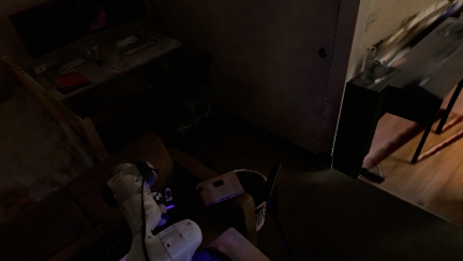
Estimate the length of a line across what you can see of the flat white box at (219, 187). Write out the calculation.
Actual size ≈ 22.9 cm
Opposite edges: (200, 195), (239, 181)
Size in the image = sqrt((239 - 200)^2 + (195 - 181)^2) = 41 px
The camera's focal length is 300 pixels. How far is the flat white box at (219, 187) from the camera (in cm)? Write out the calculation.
Distance from the camera = focal length * actual size / size in the image = 300 * 22.9 / 41 = 167.6 cm
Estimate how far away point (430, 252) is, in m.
2.041
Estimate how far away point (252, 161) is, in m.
2.862
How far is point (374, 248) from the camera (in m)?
2.106
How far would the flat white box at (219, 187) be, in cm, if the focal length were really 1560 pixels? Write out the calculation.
Distance from the camera = focal length * actual size / size in the image = 1560 * 22.9 / 41 = 871.3 cm
